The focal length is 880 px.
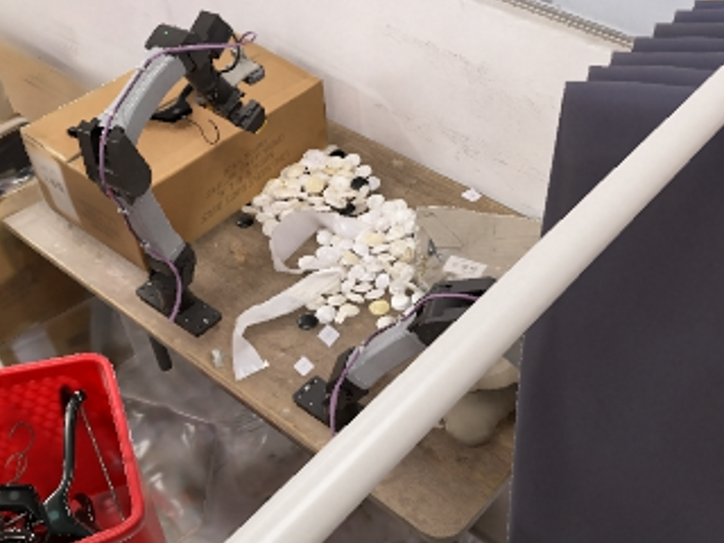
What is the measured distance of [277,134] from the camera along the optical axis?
207.4cm

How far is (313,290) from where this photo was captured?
1870mm

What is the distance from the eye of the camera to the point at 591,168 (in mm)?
716

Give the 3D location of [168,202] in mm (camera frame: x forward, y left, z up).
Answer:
(1914, 403, 142)

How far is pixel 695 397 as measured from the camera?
0.78 metres

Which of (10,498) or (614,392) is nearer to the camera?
(614,392)

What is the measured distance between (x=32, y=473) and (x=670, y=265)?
144.5 centimetres

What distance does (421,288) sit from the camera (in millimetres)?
1865

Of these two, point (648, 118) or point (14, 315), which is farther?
point (14, 315)

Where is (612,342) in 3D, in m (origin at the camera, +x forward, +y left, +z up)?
(0.819, -0.240, -0.068)

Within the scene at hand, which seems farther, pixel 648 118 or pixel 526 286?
pixel 648 118

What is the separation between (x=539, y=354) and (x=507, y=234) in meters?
1.08

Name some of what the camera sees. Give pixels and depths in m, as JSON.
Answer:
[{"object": "long whitish strip", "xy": [286, 229], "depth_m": 1.986}]

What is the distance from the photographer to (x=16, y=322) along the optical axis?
2.30 meters

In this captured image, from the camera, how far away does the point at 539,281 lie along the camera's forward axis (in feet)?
1.08

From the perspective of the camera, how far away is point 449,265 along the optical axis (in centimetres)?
188.8

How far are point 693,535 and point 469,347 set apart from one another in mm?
723

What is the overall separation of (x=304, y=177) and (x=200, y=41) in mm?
556
